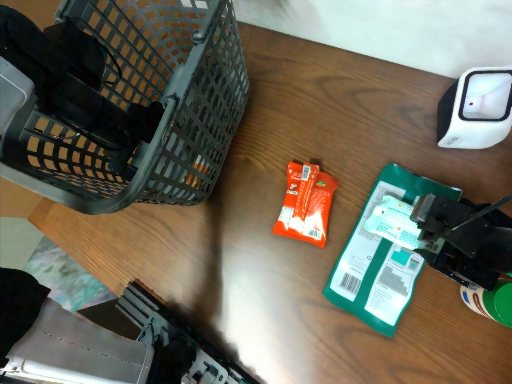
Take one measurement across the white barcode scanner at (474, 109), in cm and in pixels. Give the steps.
Actual size ~ 14.6 cm
Edges: (474, 67), (474, 149)
Size in the image = 149 - 67 = 82 px
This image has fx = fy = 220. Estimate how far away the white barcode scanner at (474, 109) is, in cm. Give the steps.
Depth = focal length * actual size / size in the image = 220 * 14.6 / 82 = 39.2 cm
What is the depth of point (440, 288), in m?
0.41
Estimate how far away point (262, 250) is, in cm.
49.5
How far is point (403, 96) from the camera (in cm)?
49.3
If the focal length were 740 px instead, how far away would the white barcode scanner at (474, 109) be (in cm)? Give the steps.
Depth = focal length * actual size / size in the image = 740 * 14.6 / 82 = 131.8 cm
